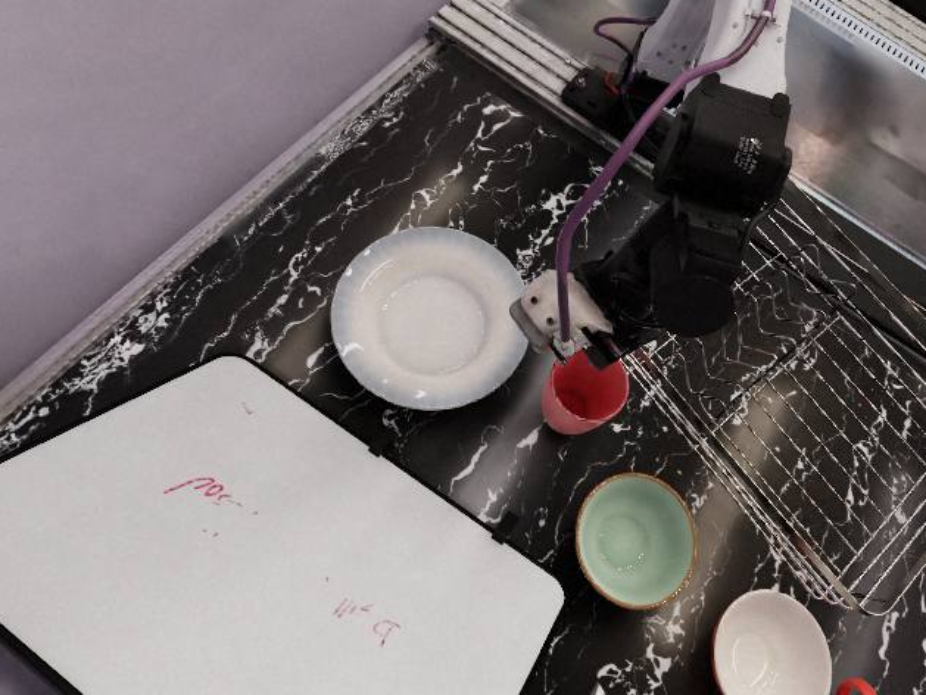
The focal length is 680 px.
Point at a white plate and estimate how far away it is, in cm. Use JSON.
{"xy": [433, 327], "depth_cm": 75.8}
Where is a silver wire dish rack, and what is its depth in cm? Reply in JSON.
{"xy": [716, 442], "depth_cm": 65.8}
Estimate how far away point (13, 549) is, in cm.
45.8
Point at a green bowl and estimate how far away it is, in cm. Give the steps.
Pixel: (645, 544)
Opposite edges: (574, 541), (697, 541)
Size in pixels = 697 - 574 = 123 px
Real size ≈ 12.2 cm
Distance = focal length · real size / size in pixels = 680 · 12.2 / 123 = 67.4 cm
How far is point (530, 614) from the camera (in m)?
0.588
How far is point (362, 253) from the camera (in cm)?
73.9
